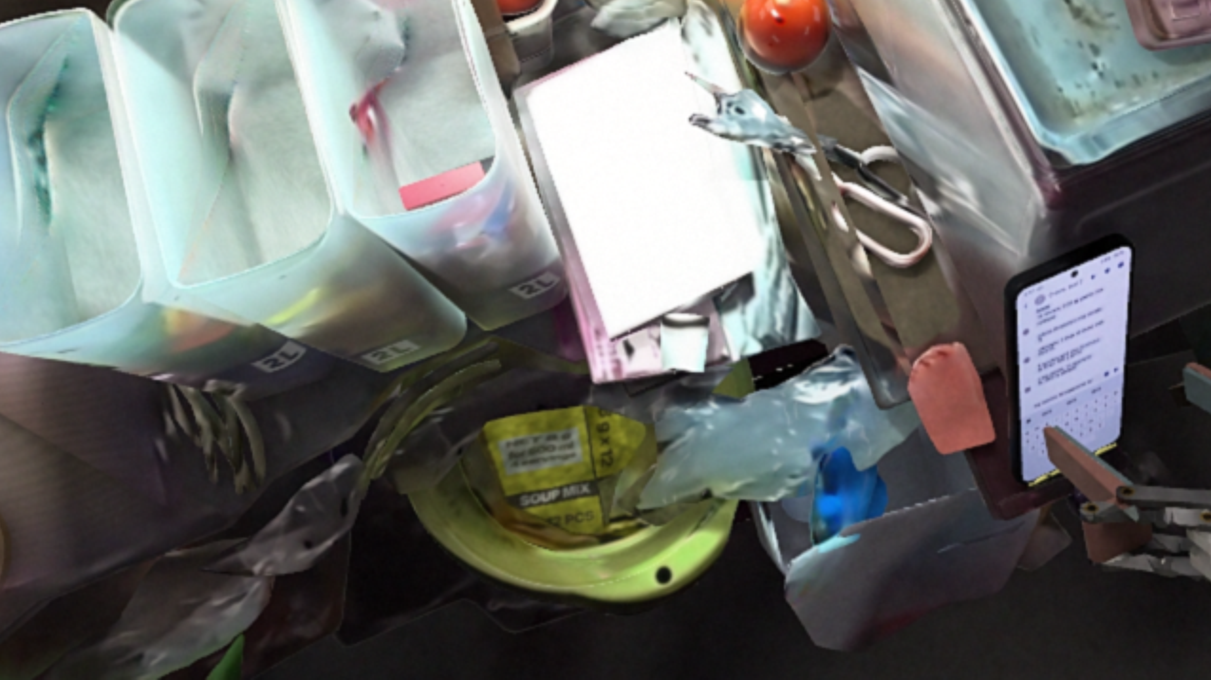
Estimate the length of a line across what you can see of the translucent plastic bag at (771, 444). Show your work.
Actual span ≈ 7.7 cm
Edge pixels: (752, 393), (792, 497)
Span in pixels = √((792 - 752)² + (497 - 393)²) = 111 px
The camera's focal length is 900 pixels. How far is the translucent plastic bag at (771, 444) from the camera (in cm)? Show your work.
Distance from the camera = focal length · actual span / span in pixels = 900 · 7.7 / 111 = 62.4 cm
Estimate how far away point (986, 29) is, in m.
0.436
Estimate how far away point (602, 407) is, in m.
0.648
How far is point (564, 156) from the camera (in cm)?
63.0
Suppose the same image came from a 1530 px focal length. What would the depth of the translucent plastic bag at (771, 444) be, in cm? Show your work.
Distance from the camera = focal length · actual span / span in pixels = 1530 · 7.7 / 111 = 106.1 cm
